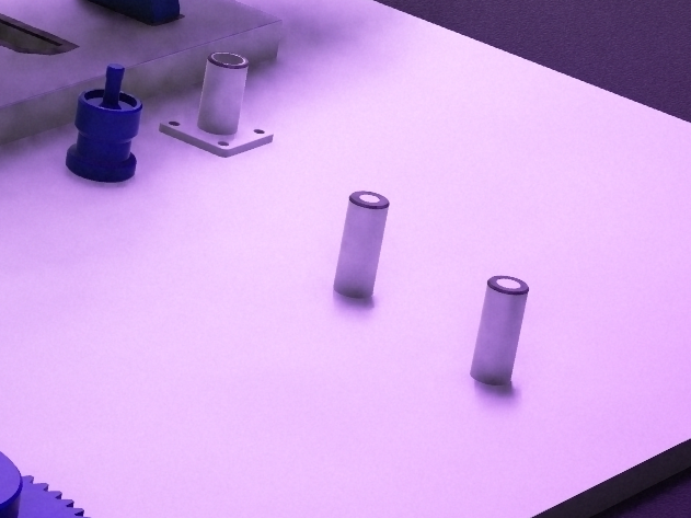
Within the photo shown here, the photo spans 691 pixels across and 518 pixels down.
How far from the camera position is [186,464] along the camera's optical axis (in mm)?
761

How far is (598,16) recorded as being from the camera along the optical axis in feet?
3.419

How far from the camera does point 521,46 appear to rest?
1013mm

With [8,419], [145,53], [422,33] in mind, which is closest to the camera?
[8,419]

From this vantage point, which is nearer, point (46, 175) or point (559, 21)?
point (46, 175)

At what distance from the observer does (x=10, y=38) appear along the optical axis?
92.5 centimetres

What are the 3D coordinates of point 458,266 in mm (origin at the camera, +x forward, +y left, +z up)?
(865, -22, -1)

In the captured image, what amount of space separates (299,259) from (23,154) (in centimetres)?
6.4

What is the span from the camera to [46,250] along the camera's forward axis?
838 mm

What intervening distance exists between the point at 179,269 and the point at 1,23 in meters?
0.107

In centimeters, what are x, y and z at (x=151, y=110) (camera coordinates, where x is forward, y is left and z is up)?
(91.6, 3.9, 3.0)

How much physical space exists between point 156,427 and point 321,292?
77mm

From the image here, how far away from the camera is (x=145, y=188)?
2.870 feet

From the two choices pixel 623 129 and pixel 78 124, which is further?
pixel 623 129

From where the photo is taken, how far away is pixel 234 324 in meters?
0.820

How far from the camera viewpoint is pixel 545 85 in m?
0.970
